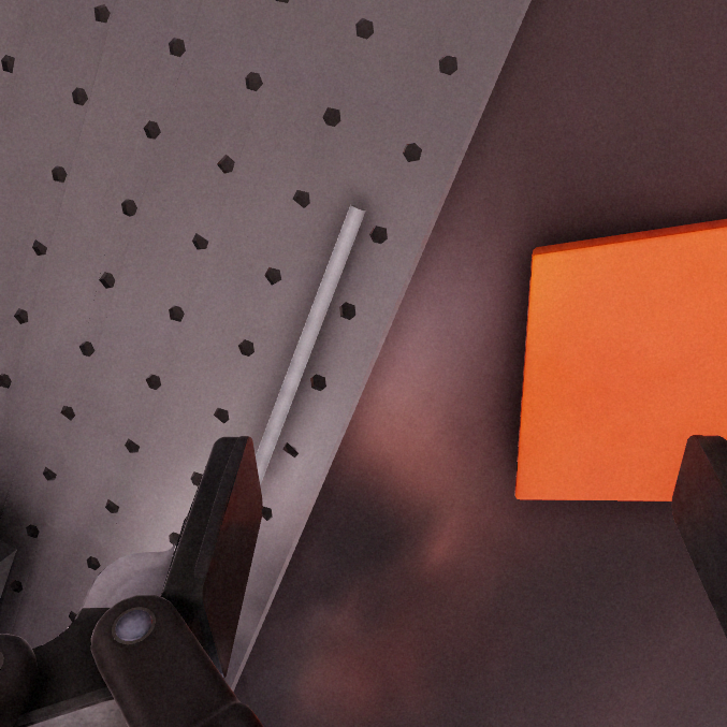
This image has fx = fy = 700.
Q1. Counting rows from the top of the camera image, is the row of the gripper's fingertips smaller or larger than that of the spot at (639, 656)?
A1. smaller

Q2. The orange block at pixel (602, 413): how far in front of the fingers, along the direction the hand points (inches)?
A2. 1.5 inches

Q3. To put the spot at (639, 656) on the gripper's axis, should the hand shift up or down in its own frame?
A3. down

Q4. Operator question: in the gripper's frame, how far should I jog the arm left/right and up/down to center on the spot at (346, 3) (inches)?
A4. left by 1.2 inches, up by 2.9 inches

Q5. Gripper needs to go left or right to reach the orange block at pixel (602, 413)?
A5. right

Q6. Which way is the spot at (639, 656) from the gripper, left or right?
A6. right

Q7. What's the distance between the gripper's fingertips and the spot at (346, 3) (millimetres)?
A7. 120 millimetres

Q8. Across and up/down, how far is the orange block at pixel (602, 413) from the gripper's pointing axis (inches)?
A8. right by 1.7 inches, down by 1.0 inches

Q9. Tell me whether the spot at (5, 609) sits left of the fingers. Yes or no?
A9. yes

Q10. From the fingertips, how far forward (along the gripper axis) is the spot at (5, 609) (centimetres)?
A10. 5.1 centimetres

